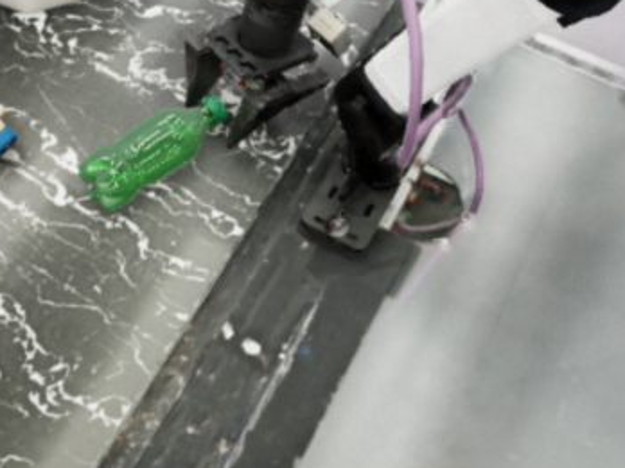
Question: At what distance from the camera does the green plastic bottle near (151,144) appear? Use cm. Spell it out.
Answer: seventy centimetres

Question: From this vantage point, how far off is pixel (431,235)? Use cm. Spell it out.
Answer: seventy-nine centimetres

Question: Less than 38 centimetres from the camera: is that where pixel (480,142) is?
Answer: no

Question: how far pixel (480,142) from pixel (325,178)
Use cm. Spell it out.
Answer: nineteen centimetres

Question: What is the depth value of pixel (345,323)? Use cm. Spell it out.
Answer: seventy-two centimetres

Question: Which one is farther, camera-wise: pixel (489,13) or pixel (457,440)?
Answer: pixel (457,440)

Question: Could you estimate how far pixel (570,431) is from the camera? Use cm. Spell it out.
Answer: seventy centimetres

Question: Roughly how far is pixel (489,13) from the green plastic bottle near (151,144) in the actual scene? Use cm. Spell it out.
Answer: thirty-four centimetres

